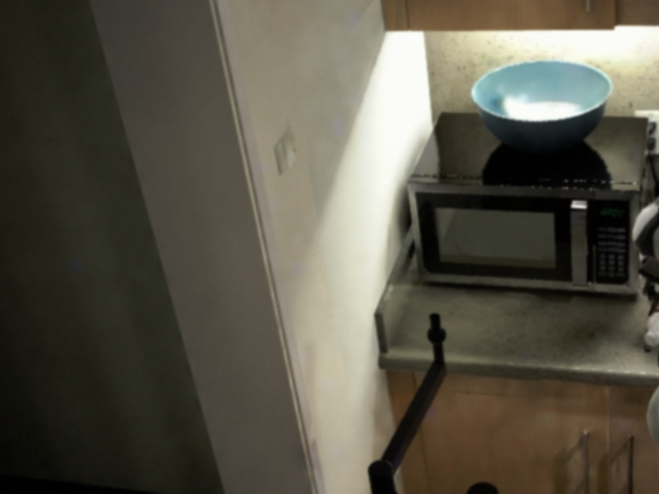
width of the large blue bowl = 0.27 m
